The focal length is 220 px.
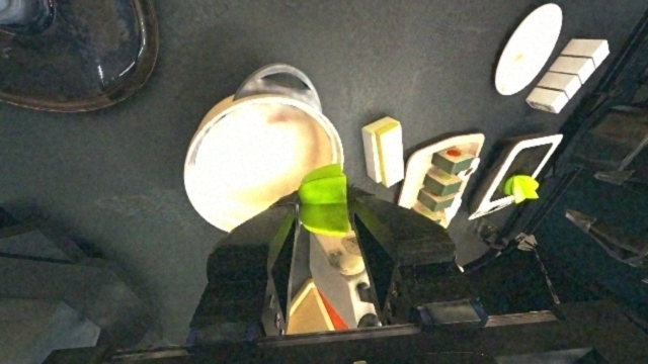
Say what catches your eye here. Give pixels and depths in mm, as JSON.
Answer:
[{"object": "green sushi slice", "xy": [444, 180], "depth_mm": 317}, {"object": "rectangular kitchenware", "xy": [519, 160], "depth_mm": 376}, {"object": "toy star fruit", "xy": [318, 209], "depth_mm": 125}, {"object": "plate", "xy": [509, 70], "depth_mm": 291}]

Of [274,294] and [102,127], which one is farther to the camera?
[102,127]

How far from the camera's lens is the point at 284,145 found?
21.3 cm

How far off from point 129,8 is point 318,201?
0.489 ft

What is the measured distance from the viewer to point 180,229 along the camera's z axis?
0.218 metres

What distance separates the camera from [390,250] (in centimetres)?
7.6

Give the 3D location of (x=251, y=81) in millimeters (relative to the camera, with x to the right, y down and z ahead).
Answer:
(-44, -61, 133)

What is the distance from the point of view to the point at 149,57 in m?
0.136

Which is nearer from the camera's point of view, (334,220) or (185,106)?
(334,220)

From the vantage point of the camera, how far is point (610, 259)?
0.594m

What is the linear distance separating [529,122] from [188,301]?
0.607 meters

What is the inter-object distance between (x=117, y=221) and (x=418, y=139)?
0.337 m

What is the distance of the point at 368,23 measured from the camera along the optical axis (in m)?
0.189

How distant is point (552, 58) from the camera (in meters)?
0.320

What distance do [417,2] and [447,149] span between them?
0.191 m

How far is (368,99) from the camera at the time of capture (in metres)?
0.229

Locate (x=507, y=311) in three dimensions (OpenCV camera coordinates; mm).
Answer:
(502, 355, 595)

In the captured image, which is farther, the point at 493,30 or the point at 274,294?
the point at 493,30
